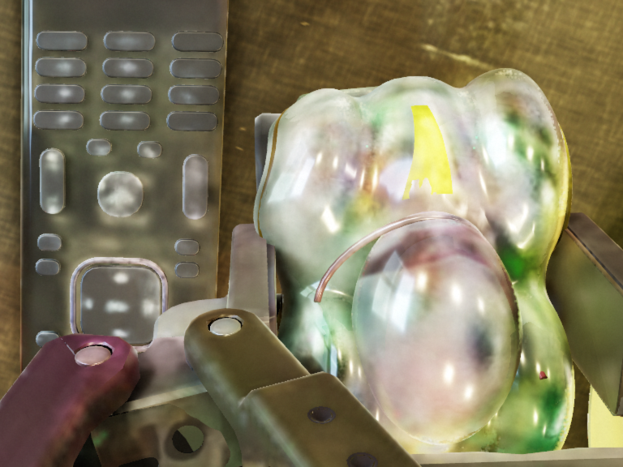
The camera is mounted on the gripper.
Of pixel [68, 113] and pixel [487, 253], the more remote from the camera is pixel [68, 113].
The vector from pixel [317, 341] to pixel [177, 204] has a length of 8.9 cm.
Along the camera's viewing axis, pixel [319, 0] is 23.5 cm out.
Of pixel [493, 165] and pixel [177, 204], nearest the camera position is pixel [493, 165].
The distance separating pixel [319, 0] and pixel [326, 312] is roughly 11.8 cm.
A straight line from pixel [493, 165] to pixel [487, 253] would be 1.7 cm long.
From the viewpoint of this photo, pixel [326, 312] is 14.7 cm away.
